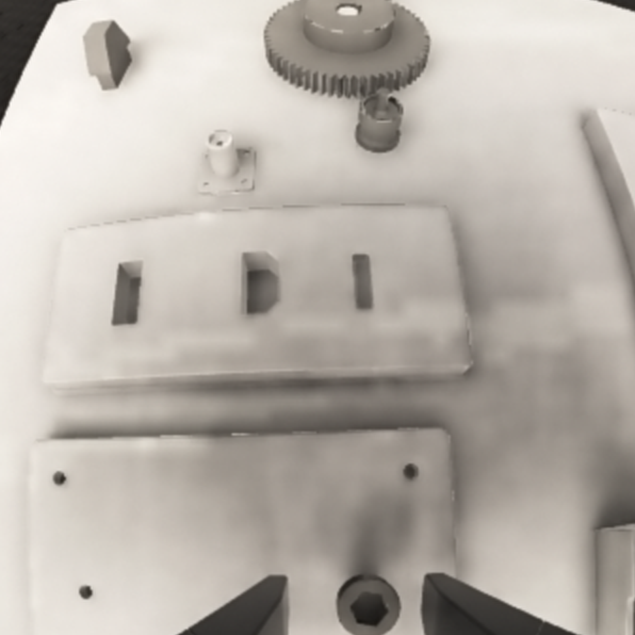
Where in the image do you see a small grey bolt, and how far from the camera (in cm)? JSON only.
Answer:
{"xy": [358, 600], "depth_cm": 9.1}

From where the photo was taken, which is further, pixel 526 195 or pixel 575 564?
pixel 526 195

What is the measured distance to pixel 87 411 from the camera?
129 millimetres

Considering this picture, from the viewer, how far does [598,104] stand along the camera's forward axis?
0.581 feet

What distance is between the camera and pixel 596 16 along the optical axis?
0.21 metres

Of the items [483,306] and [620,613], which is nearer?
[620,613]

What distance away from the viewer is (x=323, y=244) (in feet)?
0.45

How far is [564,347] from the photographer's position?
0.14 meters

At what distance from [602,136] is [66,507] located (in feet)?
0.68

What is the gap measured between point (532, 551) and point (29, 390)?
5.89 inches

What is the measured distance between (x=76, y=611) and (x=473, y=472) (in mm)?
110

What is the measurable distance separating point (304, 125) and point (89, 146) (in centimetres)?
7.8

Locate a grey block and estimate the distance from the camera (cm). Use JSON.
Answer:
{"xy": [106, 44], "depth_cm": 15.8}

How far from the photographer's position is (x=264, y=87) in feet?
0.57

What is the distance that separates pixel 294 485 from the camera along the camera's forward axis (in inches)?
4.48

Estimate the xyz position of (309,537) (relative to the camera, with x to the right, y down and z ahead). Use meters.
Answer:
(-0.002, 0.051, 0.109)

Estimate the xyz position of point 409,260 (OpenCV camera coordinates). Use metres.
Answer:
(0.025, -0.016, 0.136)

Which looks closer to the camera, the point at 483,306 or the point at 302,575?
the point at 302,575

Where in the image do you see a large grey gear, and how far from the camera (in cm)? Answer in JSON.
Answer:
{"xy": [326, 51], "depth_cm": 16.8}

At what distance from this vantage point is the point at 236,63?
7.10 inches
